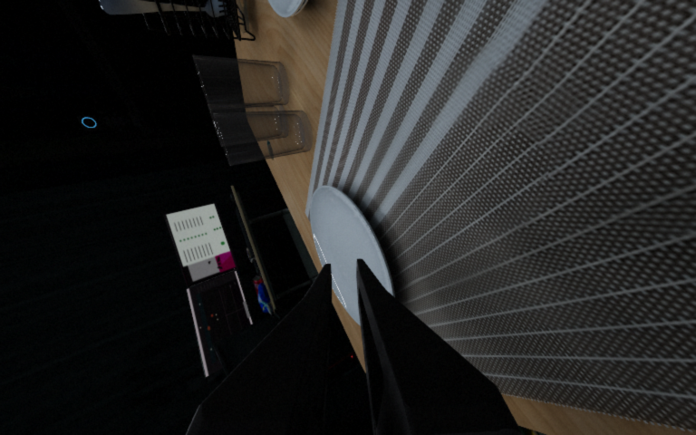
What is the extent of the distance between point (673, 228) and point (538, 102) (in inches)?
2.39

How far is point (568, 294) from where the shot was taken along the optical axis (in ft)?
0.313

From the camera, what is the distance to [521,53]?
0.280ft

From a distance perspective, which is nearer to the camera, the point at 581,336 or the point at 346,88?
the point at 581,336

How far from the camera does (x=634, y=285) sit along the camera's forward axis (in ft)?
0.255

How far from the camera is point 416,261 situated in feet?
0.583

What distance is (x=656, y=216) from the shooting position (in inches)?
2.72

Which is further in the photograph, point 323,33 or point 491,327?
point 323,33

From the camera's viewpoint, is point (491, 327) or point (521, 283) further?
point (491, 327)

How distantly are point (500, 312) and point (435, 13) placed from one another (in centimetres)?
17.3

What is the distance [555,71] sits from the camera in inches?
3.10

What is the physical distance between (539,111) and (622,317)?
90mm

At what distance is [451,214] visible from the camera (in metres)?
0.135

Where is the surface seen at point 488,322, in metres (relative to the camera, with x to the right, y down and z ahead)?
(0.092, 0.068, 0.135)

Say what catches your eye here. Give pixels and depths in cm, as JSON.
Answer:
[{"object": "black wire cutlery basket", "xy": [239, 17], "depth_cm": 37.8}, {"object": "clear glass", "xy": [276, 140], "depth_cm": 26.0}]

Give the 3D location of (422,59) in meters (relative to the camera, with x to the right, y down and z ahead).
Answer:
(0.044, -0.093, 0.121)

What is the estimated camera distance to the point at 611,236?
79 millimetres

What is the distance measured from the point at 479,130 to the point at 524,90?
0.022 metres
